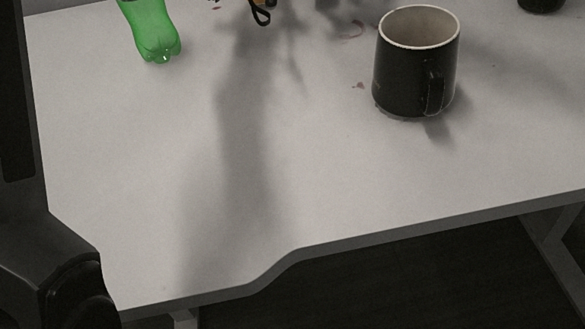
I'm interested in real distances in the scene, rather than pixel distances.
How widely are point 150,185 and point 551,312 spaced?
1.029m

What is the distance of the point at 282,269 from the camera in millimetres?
414

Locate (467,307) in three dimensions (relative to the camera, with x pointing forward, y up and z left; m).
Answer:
(1.083, -0.357, -0.438)

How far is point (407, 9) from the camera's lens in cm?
47.8

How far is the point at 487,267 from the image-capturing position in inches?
44.98

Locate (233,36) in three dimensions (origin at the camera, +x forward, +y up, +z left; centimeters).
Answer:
(65.0, 19.3, 8.9)

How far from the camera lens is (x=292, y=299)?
1.151 meters

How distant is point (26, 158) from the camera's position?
0.193 m

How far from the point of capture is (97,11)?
29.59 inches

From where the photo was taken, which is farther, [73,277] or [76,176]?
[76,176]

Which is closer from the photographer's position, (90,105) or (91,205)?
(91,205)

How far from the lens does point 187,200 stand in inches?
17.99

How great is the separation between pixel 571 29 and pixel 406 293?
0.762 m

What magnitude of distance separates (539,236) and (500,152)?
0.839m

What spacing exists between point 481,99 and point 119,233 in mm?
424

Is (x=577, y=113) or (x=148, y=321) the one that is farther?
(x=148, y=321)

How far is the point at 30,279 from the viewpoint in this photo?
0.167 meters
